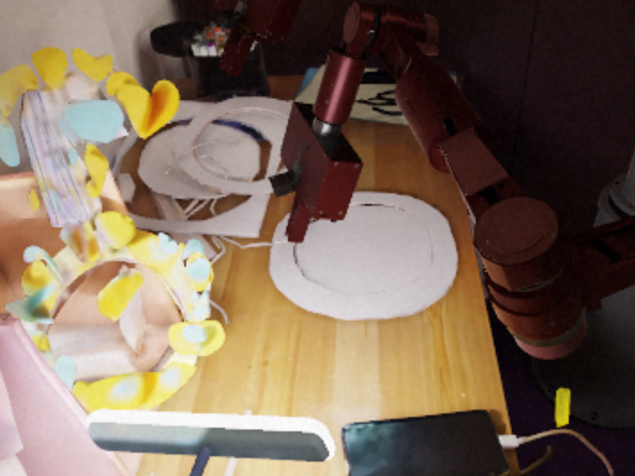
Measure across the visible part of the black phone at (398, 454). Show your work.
Real size: about 16.4 cm
Endpoints: (343, 460), (502, 444)
Size in the image = sqrt((502 - 343)^2 + (460 - 444)^2) = 160 px
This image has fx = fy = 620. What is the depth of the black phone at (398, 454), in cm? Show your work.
Distance from the camera = focal length * real size / size in the image = 620 * 16.4 / 160 = 63.5 cm
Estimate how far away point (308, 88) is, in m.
1.294
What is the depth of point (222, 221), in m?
0.960
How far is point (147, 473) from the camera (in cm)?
64.7
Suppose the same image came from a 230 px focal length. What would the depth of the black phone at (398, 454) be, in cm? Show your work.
Distance from the camera = focal length * real size / size in the image = 230 * 16.4 / 160 = 23.6 cm
